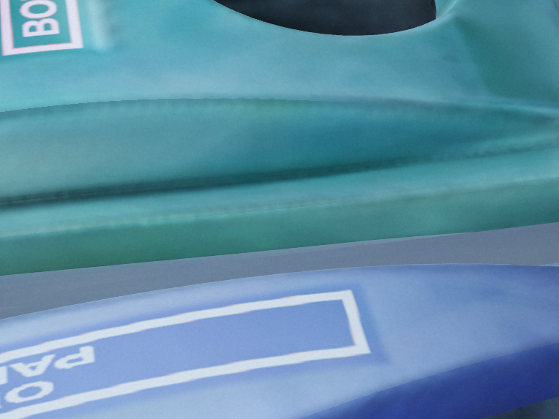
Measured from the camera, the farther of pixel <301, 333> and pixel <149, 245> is pixel <149, 245>.
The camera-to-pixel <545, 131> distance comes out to 64.7 centimetres.
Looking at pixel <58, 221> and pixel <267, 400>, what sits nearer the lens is pixel <267, 400>.
